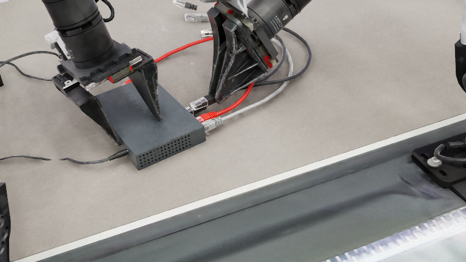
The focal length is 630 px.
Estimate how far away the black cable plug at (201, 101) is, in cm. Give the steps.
True size ≈ 3.4 cm
Edges: (190, 106), (214, 97)
Apparent size = √((214 − 190)² + (106 − 97)²) = 26 px
Distance = focal length × true size / apparent size = 630 × 3.4 / 26 = 82.4 cm
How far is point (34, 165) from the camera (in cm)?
82.4
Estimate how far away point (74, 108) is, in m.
0.922
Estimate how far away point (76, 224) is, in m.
0.731
